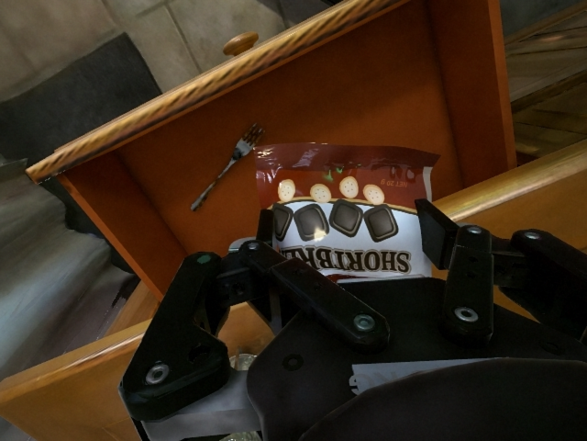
The point at x=526, y=205 is less than 0.6 m from camera, true?
[A] No
[B] Yes
[B]
Range to the wooden furniture at x=574, y=23?
[A] 0.264 m
[B] 0.771 m
[C] 0.378 m
[D] 0.540 m
[B]
What's the distance to the fork at x=238, y=152 from the camera position?
[A] 0.455 m
[B] 0.979 m
[C] 0.211 m
[A]
How far does the camera sit from the point at x=242, y=268?
[A] 0.164 m
[B] 0.078 m
[C] 0.113 m
[C]
depth from camera for the point at x=0, y=194
[A] 0.877 m
[B] 1.664 m
[A]
Could you check if the point at x=354, y=39 is closer to the camera than 0.2 m?
[A] Yes
[B] No
[B]
